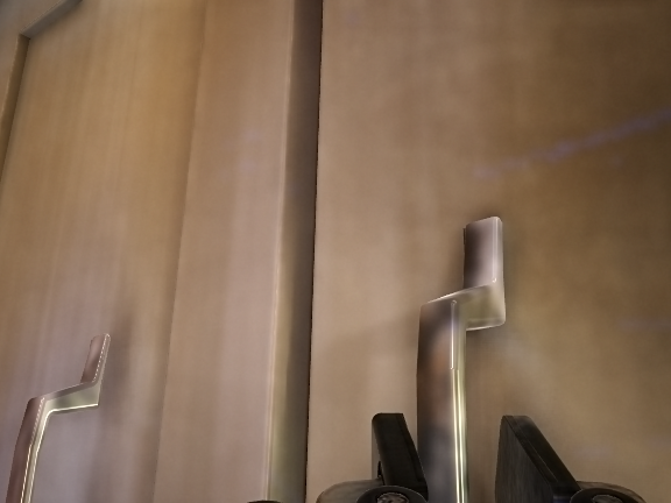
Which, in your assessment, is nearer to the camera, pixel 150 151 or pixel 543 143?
pixel 543 143

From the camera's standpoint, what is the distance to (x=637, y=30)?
0.629ft

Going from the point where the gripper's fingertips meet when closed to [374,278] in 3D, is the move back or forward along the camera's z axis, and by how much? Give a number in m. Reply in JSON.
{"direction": "forward", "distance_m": 0.058}

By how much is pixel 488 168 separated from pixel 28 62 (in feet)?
1.200

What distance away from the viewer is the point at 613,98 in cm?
19.1

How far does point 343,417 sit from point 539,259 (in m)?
0.073

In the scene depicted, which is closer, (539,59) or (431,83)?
(539,59)

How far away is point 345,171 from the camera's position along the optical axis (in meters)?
0.248

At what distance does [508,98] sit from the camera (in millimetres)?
213

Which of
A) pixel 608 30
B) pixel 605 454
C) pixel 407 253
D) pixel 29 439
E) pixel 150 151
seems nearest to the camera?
pixel 605 454

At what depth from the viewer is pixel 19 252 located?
407 millimetres

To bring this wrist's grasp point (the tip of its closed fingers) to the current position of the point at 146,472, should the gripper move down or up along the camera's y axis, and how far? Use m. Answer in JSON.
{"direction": "down", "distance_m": 0.036}

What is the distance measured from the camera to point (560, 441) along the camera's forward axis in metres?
0.173

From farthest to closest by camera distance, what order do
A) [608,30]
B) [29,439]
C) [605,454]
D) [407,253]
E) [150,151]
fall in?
[150,151] > [29,439] > [407,253] > [608,30] > [605,454]

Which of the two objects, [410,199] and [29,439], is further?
[29,439]

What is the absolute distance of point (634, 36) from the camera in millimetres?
192

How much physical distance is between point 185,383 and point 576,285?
0.483ft

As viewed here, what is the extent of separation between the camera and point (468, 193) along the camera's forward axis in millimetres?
212

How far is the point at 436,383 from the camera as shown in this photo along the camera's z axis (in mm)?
168

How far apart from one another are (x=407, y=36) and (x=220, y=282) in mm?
107

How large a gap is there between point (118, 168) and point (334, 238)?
0.164 meters

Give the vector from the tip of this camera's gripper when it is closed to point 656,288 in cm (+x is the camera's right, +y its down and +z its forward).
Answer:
(4.7, -3.7, 0.2)

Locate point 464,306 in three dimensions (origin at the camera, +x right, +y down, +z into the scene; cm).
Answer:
(3.0, 1.3, 17.6)

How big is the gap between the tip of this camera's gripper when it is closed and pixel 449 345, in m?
0.024

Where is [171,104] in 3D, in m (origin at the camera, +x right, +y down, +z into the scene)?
(-0.075, -0.067, 0.351)

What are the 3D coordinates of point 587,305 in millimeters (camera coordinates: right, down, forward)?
(60, 13, 179)

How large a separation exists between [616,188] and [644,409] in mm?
53
